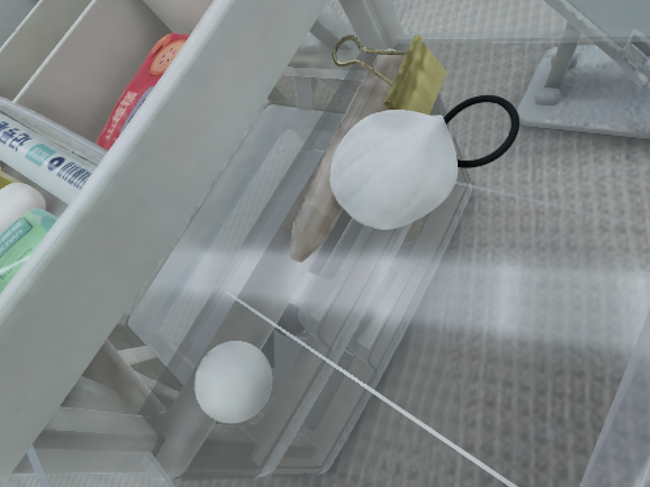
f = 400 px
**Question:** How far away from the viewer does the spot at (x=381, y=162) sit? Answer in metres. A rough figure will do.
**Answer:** 0.12

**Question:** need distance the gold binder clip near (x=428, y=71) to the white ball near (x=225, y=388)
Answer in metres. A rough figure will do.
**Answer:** 0.13

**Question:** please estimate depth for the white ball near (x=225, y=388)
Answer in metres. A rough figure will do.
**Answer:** 0.12

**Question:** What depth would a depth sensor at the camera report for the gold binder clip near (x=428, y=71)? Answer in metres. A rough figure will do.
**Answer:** 0.15

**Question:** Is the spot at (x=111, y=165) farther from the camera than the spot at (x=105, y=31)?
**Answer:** No

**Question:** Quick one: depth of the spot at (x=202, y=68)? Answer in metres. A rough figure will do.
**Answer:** 0.11

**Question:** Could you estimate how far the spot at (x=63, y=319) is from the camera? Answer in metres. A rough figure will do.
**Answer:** 0.10

